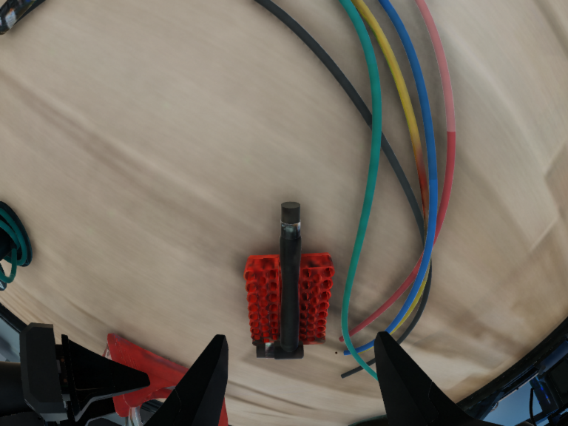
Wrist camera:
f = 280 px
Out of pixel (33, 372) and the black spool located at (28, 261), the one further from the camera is the black spool located at (28, 261).
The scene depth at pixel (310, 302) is 0.154 m.
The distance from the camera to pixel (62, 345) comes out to 0.128 m.
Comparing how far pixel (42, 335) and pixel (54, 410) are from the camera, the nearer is pixel (54, 410).
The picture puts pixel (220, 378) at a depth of 0.097 m.
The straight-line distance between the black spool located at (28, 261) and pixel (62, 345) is 0.094 m.
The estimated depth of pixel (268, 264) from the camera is 0.148 m.
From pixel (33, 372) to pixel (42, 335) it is 0.026 m.
